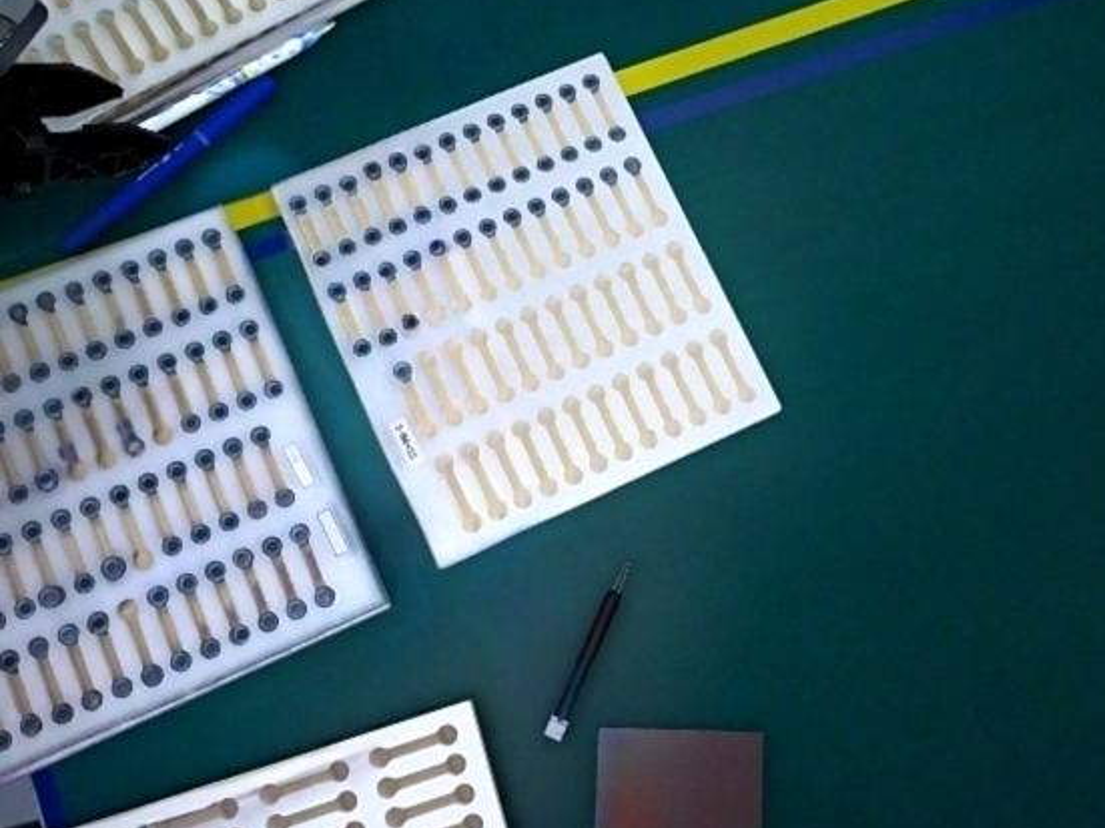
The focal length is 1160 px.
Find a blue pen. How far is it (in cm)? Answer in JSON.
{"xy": [183, 149], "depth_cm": 66.8}
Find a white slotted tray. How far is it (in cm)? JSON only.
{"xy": [109, 442], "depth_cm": 62.4}
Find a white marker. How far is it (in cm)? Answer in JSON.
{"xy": [229, 75], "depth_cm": 67.8}
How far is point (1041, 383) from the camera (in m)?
0.691
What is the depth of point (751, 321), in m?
0.684
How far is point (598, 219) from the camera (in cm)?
68.9
